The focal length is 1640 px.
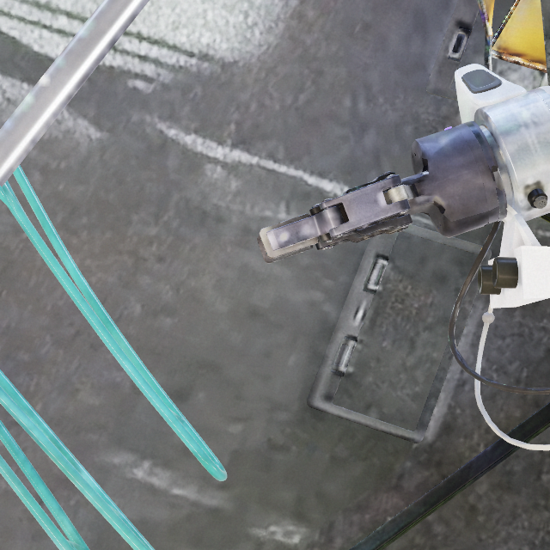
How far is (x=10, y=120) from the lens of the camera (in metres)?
1.098

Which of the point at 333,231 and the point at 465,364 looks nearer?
the point at 333,231

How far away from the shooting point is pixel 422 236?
2729 mm

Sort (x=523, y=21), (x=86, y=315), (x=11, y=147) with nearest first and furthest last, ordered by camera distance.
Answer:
(x=11, y=147), (x=86, y=315), (x=523, y=21)

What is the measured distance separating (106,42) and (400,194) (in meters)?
0.225

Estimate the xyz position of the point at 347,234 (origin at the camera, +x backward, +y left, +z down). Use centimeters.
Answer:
(-113.7, -5.0, -2.8)

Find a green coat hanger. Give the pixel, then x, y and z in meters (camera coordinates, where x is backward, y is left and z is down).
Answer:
(106,332), at (-1.177, 0.121, 0.041)

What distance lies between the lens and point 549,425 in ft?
8.011

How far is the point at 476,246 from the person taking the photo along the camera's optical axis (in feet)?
8.876

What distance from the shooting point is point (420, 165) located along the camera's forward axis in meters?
1.159

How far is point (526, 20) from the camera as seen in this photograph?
7.773 feet

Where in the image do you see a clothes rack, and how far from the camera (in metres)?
[25,130], 1.095 metres

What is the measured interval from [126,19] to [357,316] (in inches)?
63.96

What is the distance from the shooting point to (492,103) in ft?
3.817

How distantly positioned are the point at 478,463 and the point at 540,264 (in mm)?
1349

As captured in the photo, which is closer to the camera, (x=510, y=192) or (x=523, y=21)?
(x=510, y=192)

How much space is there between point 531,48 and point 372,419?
667mm

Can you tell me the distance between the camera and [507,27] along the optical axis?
2370 mm

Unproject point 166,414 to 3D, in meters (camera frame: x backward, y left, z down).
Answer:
(-1.174, 0.078, 0.100)
